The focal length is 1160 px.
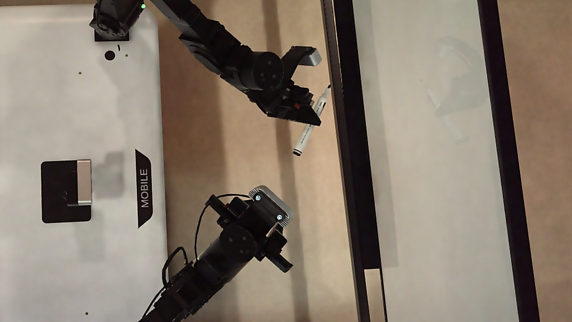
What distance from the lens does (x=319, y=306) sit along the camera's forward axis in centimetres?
276.4

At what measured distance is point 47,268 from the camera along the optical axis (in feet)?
6.584

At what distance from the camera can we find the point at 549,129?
2902 mm

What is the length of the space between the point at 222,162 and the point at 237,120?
113 mm

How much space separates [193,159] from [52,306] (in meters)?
0.872

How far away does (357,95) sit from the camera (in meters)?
2.193

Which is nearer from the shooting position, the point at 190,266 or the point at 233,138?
the point at 190,266

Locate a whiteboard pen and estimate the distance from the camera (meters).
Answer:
[308,133], 2.004 meters

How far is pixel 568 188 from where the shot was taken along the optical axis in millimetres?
2875

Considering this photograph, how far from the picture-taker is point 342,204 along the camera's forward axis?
2819 millimetres

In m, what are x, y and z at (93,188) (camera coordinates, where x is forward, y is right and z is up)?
(2.043, -0.339, -0.049)

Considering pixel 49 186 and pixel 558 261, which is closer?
pixel 49 186

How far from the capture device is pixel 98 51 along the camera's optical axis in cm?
209.6

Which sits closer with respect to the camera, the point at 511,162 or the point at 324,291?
the point at 511,162

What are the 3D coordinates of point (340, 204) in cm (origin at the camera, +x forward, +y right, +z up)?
(281.8, 13.2, -10.5)

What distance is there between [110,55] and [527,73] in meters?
1.245

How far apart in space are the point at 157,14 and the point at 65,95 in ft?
2.762

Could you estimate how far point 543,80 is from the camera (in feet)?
9.602
